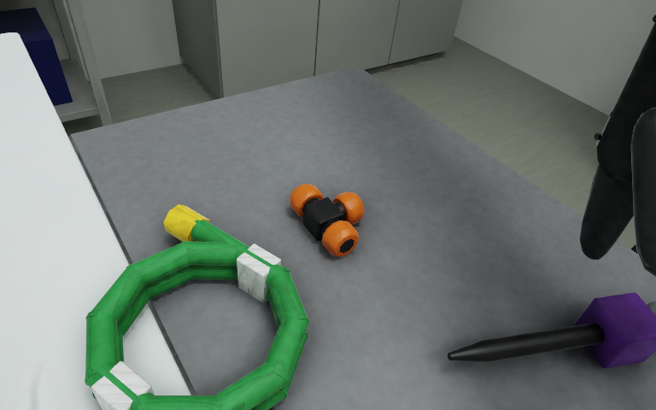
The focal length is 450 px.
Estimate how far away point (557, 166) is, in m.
1.637
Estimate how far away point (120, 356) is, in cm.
18.0
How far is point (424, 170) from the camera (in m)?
0.303
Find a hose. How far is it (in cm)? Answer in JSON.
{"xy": [147, 278], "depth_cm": 19.7}
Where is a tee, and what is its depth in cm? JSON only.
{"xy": [327, 224], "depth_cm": 23.7}
